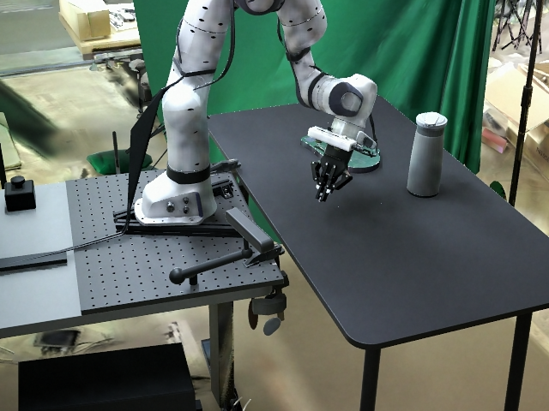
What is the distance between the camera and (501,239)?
2189 mm

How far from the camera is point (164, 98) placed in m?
1.983

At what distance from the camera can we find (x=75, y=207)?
229.7 cm

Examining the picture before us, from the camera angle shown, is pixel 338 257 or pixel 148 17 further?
pixel 148 17

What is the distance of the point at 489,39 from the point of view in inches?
109.11

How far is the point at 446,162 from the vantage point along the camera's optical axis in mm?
2568

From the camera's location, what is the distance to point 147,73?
321.4 cm

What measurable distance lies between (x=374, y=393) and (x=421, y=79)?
52.23 inches

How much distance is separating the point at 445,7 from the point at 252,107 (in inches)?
31.88

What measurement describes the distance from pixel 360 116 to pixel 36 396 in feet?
3.772

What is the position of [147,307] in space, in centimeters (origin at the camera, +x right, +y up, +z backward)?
(-30.3, -24.6, -194.2)

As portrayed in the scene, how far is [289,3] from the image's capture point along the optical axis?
6.368ft

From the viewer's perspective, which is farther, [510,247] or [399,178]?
[399,178]

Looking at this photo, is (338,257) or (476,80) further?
(476,80)

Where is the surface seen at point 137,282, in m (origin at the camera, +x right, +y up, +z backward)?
(-0.336, -0.190, -1.988)

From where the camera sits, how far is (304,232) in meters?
2.202

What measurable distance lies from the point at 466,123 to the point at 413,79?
9.88 inches
